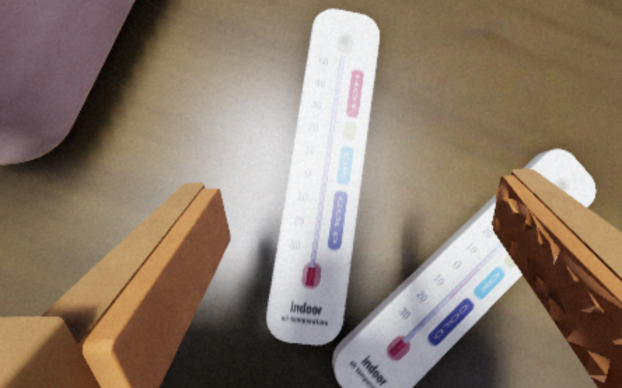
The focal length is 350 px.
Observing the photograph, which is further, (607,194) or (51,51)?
(607,194)

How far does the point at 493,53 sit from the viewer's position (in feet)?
0.528

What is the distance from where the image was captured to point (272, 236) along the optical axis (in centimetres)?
15.2

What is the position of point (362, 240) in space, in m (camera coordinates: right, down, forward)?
(0.023, 0.020, 0.153)

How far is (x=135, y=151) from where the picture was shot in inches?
6.03

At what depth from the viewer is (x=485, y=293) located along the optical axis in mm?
143

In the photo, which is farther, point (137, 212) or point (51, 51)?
point (137, 212)

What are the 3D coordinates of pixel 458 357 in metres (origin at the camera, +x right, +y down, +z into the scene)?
(0.065, 0.071, 0.150)

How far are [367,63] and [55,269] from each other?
153mm

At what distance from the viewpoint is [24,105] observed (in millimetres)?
122

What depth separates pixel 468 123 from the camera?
15.8 cm

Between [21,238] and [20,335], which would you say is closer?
[20,335]

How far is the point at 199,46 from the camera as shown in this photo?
15.7cm

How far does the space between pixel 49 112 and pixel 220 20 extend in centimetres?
7.7

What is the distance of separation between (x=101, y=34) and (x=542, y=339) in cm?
22.7

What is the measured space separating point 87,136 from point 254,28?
8.5cm

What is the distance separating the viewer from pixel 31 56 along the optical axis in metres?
0.116

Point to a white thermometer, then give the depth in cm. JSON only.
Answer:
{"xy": [314, 244], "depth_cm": 14.3}
